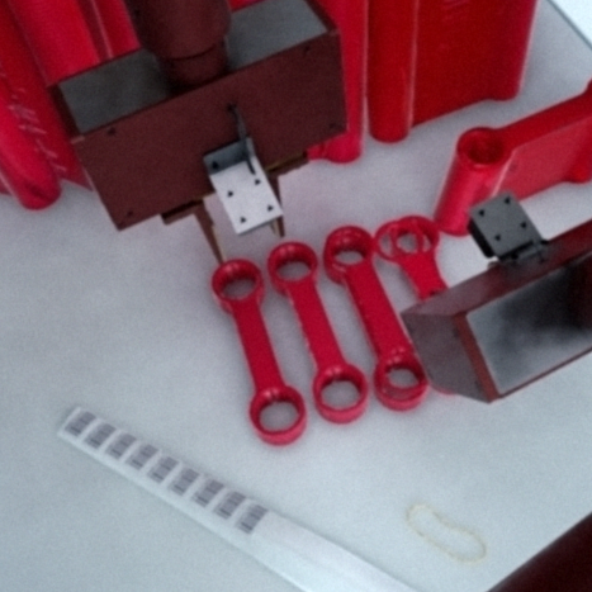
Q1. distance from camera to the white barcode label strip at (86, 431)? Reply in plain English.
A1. Approximately 58.7 cm.

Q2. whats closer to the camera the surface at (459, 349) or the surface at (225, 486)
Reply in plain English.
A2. The surface at (459, 349).

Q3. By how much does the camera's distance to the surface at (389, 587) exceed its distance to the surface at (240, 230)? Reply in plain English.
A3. Approximately 8.1 cm.

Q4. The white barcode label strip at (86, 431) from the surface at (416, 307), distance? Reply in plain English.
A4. Roughly 29.1 cm in a straight line.

